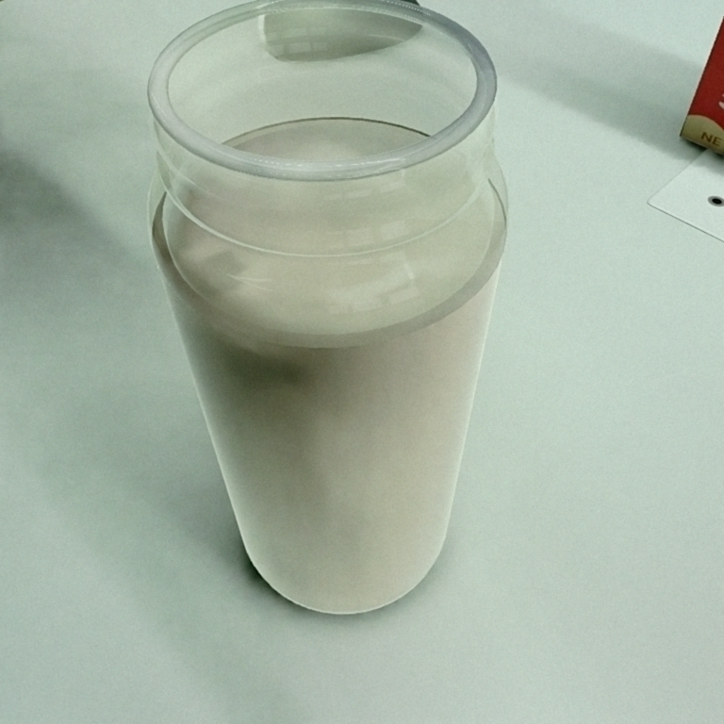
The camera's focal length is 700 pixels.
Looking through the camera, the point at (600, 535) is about 9.5 inches away.
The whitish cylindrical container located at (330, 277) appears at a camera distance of 4.4 inches.
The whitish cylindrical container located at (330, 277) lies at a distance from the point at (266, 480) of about 2.6 inches.
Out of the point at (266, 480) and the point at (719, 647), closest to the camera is the point at (266, 480).
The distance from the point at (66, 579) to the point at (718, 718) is 8.2 inches.
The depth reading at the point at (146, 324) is 12.0 inches.
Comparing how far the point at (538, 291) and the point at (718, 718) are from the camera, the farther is the point at (538, 291).
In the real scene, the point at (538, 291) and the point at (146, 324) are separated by 6.9 inches, point to point.
